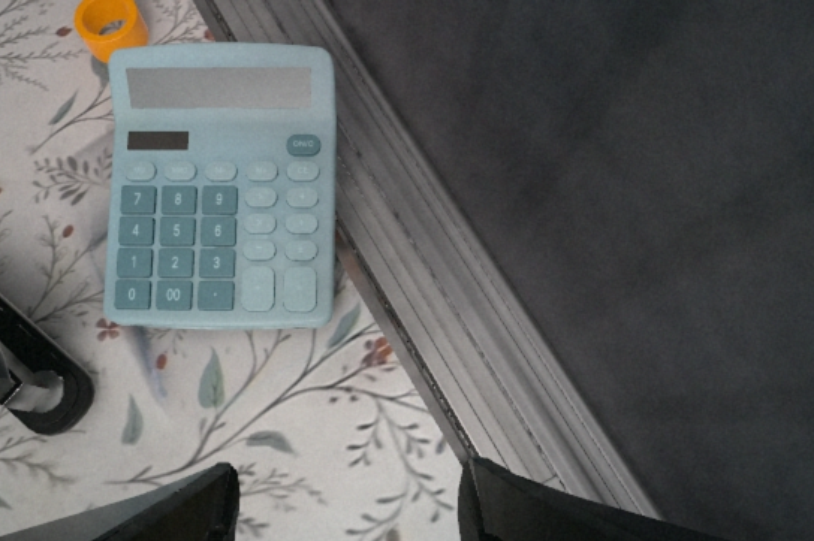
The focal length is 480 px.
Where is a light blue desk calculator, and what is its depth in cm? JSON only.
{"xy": [240, 181], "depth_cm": 25.5}
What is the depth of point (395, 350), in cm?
33.4
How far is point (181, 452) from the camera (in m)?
0.246
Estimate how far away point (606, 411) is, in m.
0.278
